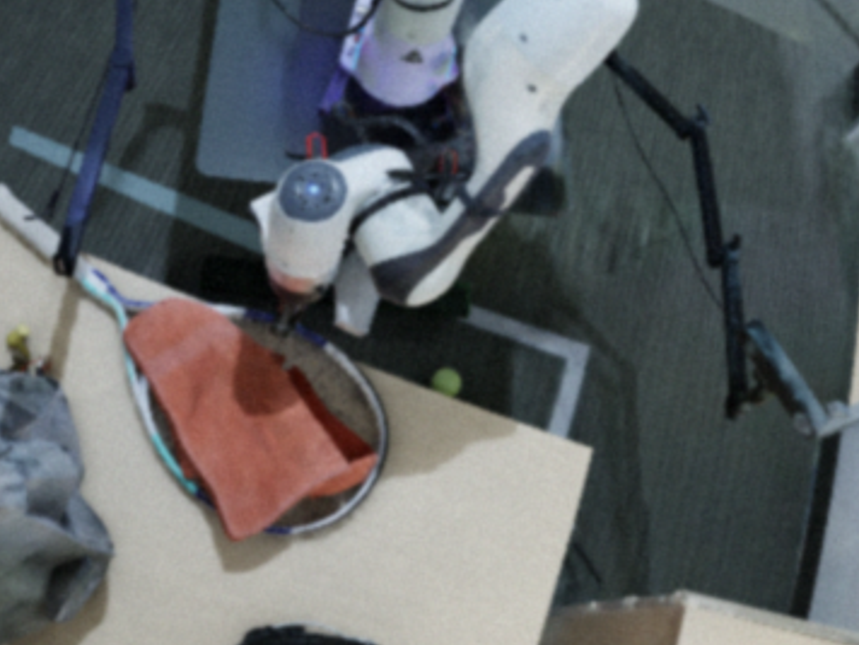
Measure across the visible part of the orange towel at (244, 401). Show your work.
Real size ≈ 19.7 cm
Edge pixels: (176, 451), (296, 365)
Size in pixels = √((296 - 176)² + (451 - 365)²) = 148 px
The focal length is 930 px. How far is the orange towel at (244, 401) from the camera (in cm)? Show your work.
Depth = focal length · real size / size in pixels = 930 · 19.7 / 148 = 123.8 cm
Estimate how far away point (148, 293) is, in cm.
129.9
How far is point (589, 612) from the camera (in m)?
1.557
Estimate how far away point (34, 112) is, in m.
2.232
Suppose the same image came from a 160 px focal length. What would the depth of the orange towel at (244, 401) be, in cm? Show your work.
Depth = focal length · real size / size in pixels = 160 · 19.7 / 148 = 21.3 cm
